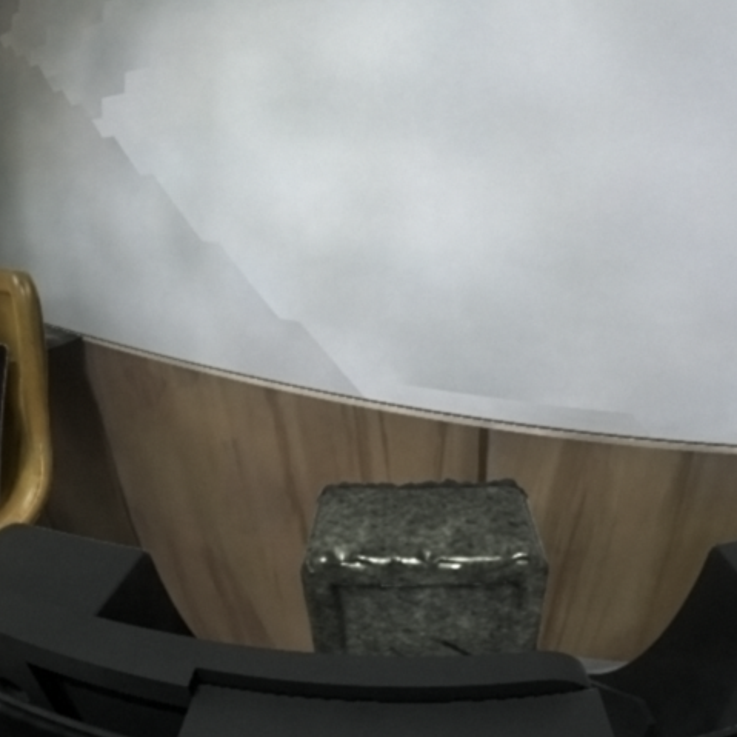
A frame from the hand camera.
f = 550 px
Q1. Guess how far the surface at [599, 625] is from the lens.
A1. Close to 53.5cm.

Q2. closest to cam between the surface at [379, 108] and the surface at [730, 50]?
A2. That would be the surface at [730, 50].

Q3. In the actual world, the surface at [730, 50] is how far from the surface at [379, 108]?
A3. My estimate is 29.2cm.

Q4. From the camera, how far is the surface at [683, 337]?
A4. Around 38.9cm.

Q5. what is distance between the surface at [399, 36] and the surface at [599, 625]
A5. About 62.4cm apart.

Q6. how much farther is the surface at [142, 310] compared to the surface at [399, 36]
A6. Estimated 26.1cm.

